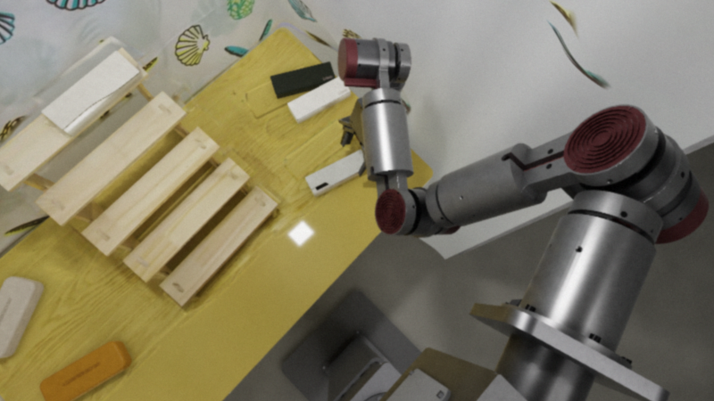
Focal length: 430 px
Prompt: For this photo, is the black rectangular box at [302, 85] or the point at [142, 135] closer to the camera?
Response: the point at [142, 135]

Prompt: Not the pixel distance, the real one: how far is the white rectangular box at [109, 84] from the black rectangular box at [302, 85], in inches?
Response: 18.0 inches

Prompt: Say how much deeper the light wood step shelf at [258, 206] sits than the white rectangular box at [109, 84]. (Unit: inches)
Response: 9.0 inches

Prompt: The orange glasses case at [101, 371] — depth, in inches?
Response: 35.5 inches

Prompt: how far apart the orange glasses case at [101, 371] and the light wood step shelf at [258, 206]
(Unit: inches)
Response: 18.3 inches

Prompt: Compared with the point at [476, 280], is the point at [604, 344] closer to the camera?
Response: yes

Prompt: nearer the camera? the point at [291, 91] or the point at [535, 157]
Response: the point at [535, 157]

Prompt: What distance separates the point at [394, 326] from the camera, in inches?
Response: 65.1 inches

